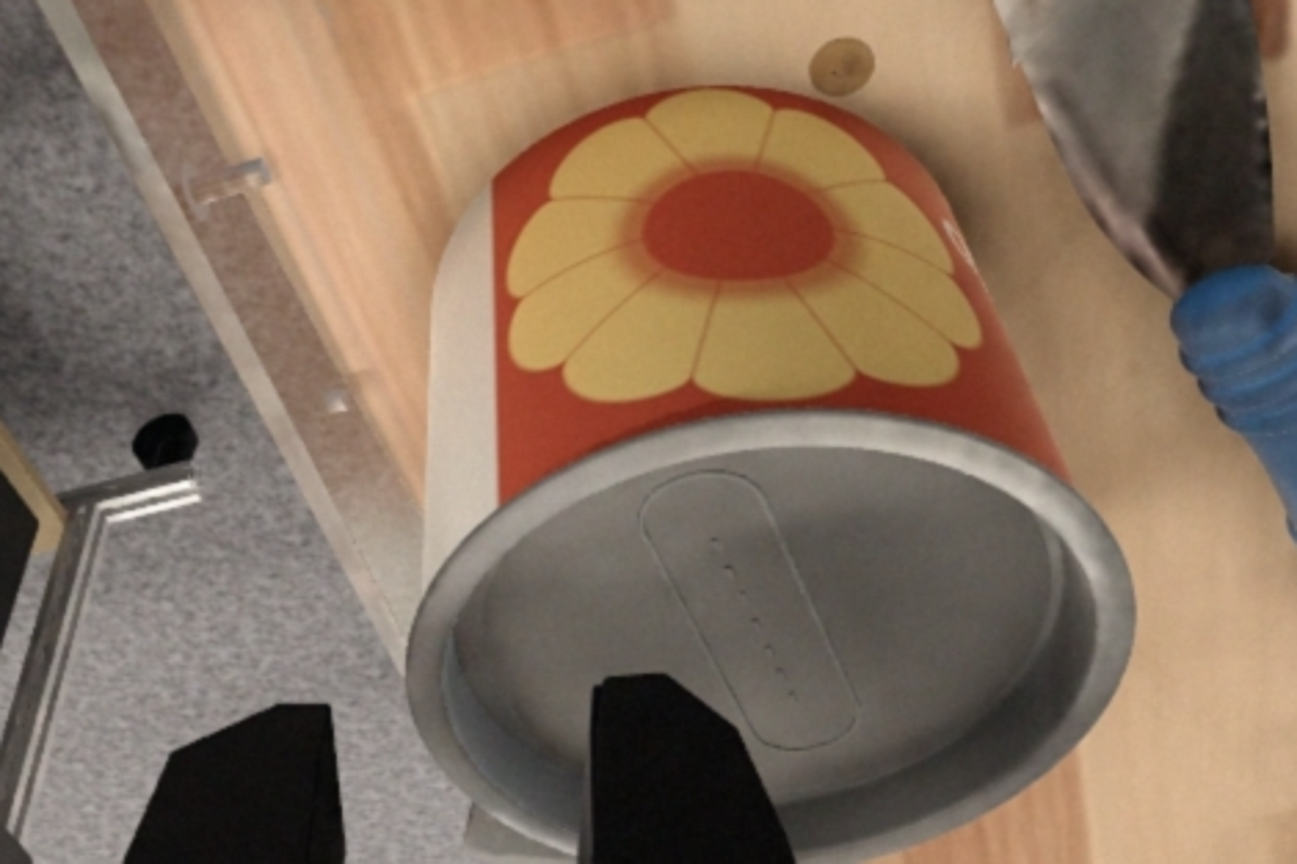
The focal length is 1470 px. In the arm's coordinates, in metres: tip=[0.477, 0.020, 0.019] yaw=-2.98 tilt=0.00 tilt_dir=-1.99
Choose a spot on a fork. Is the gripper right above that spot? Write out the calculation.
Fork: pixel (1110, 89)
Going straight down, the gripper lands at: (454, 613)
Gap right in the image ~ 0.070 m
Gap up in the image ~ 0.030 m
Image right, in the arm's axes = (cos(yaw), sin(yaw)) = (cos(-2.98), sin(-2.98)) = (-0.987, -0.161)
Image up, in the arm's axes = (-sin(yaw), cos(yaw)) = (0.161, -0.987)
Move = gap right * image right + gap up * image up = 0.070 * (-0.987, -0.161) + 0.030 * (0.161, -0.987) = (-0.064, -0.041) m
Target = tip + move = (0.477, 0.020) + (-0.064, -0.041) = (0.413, -0.021) m
Length of the move = sqrt((-0.064)**2 + (-0.041)**2) = 0.076 m
Lined up (within 0.02 m)? 0.076 >= 0.02, so no
